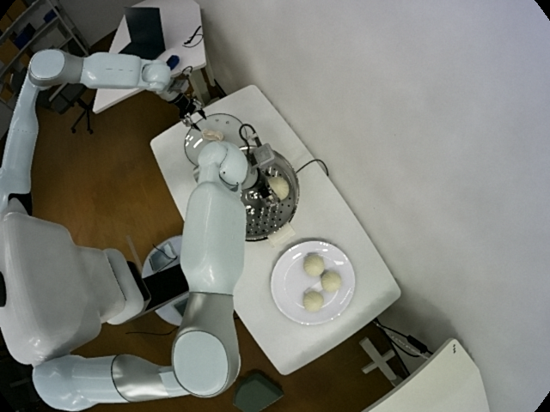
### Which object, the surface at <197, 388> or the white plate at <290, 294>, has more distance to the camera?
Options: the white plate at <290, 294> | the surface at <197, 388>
the white plate at <290, 294>

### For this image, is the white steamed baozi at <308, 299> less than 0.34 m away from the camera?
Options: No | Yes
No

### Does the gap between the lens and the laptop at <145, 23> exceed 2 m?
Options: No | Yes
No

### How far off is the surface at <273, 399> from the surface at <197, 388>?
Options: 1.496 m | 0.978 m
1.496 m

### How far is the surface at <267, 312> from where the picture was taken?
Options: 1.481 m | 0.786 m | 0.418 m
0.786 m

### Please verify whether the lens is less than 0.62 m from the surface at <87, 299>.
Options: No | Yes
Yes

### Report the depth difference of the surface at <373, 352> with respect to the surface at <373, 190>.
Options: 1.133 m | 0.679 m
0.679 m

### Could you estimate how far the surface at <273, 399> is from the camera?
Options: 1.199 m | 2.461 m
1.199 m

